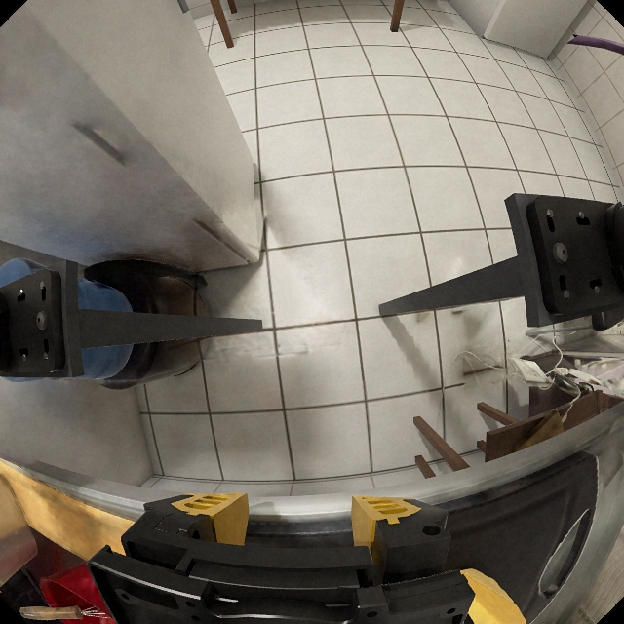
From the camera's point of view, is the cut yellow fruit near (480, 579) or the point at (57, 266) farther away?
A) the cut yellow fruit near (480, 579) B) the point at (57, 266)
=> B
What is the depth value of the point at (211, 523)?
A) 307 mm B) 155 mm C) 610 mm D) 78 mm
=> D
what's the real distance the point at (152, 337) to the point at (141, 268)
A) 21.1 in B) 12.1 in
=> A
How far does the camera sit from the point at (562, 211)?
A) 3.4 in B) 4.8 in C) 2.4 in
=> B
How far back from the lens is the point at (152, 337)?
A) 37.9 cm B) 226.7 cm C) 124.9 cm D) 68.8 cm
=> A
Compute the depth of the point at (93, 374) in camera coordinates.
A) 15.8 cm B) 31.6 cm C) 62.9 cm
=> C
